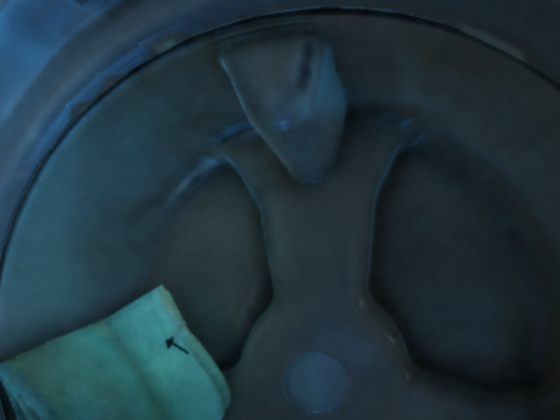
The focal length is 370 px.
Q1. The spot at 109,2: more than 4.6 cm from the lens or not?
A1. Yes.

Q2. Judging by depth only, is the spot at 294,378 nearer to the viewer than the turquoise folded towel seen at 74,392?
A2. No.

Q3. Determine whether the spot at 19,240 or the spot at 433,53 is closer to the camera.
A3. The spot at 433,53.

Q4. whats closer to the camera the spot at 413,73 or the spot at 53,237
A4. The spot at 413,73.

Q5. Could you estimate how far the spot at 452,312 is from the camera? (Unit: cm)
A5. 14.9 cm.

Q6. how far away is the spot at 19,240 from the turquoise folded towel seen at 74,392
(Unit: cm)
A6. 6.1 cm.

